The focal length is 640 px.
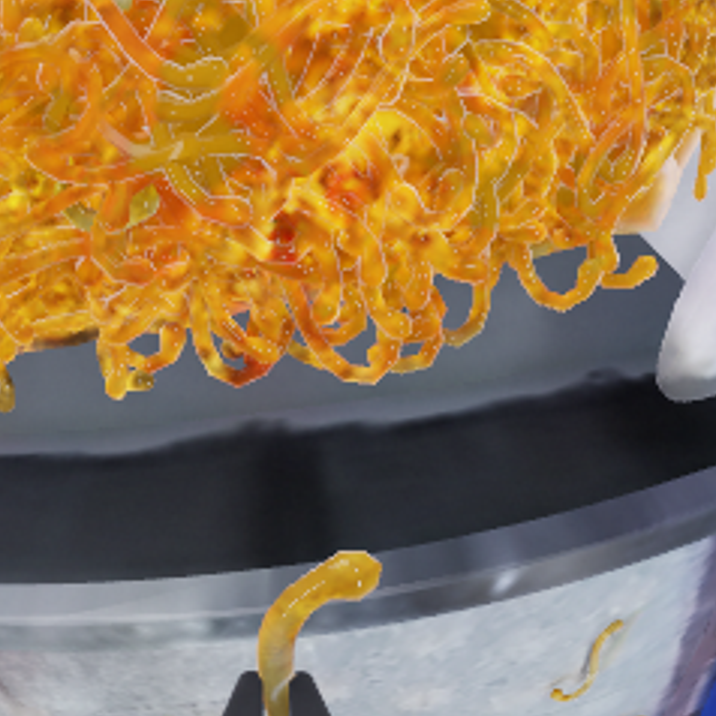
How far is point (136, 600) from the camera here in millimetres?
139

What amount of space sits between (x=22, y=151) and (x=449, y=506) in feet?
0.447

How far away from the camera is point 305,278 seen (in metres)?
0.138

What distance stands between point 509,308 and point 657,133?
9.4cm

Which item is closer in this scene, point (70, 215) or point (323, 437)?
point (70, 215)

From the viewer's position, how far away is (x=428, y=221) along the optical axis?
12.8 cm

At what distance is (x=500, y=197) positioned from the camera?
13.7cm

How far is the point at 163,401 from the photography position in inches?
8.50

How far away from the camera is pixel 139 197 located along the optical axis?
12.1 centimetres

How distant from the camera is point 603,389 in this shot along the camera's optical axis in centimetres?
21.2

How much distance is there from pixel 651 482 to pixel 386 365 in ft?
0.281

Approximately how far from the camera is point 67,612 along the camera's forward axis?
135mm

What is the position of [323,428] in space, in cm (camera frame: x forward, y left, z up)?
(21.1, 1.1, -2.3)

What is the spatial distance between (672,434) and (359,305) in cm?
11.2

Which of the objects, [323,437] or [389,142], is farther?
[323,437]

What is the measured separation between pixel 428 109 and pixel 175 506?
128 millimetres

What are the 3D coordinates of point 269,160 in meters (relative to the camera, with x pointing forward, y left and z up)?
(0.115, 0.017, 0.037)

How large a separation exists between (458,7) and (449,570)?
118mm

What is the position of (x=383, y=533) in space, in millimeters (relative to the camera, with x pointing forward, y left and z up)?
(164, -7, -46)

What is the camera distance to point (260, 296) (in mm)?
143
